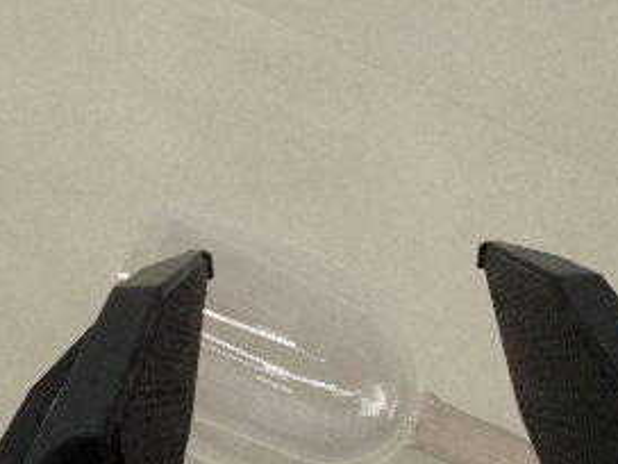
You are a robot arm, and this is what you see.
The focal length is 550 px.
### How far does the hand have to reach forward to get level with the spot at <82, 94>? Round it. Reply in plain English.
I'd say 0.15 meters.

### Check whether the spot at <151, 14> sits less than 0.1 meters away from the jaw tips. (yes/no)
No.

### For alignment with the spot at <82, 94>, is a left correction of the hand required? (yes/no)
Yes.

